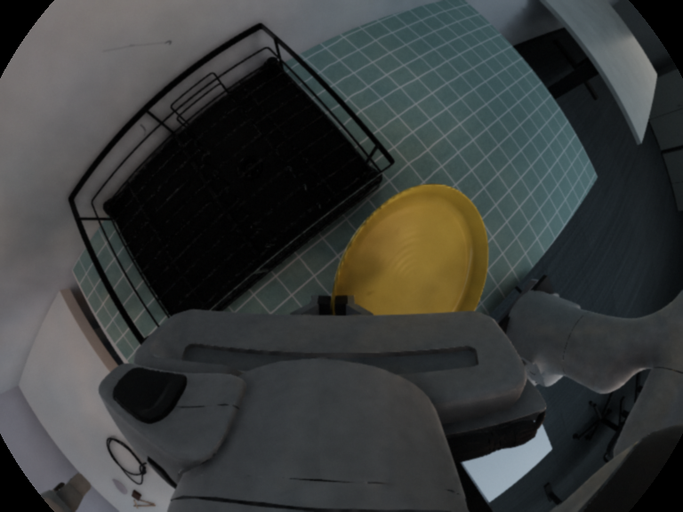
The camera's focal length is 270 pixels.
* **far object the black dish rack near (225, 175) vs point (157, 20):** black dish rack near (225, 175)
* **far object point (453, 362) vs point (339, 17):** point (339, 17)
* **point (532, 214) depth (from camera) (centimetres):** 44.8
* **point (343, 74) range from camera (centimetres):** 41.2
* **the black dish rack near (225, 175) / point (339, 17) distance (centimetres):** 36.9
